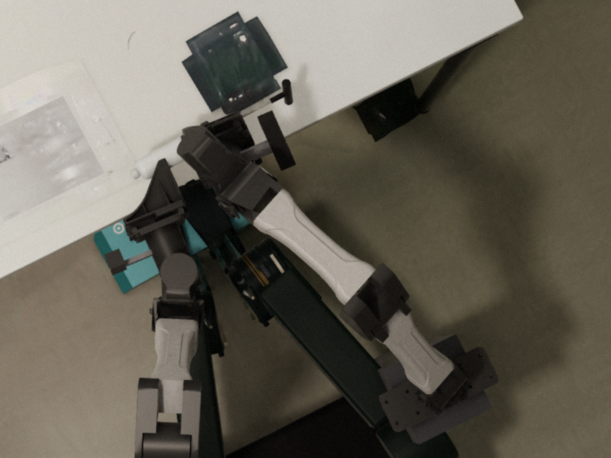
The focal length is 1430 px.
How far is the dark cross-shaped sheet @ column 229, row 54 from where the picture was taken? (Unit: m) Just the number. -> 2.41
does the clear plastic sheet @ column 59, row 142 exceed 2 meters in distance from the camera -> Yep.
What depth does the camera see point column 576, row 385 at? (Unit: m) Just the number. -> 3.14
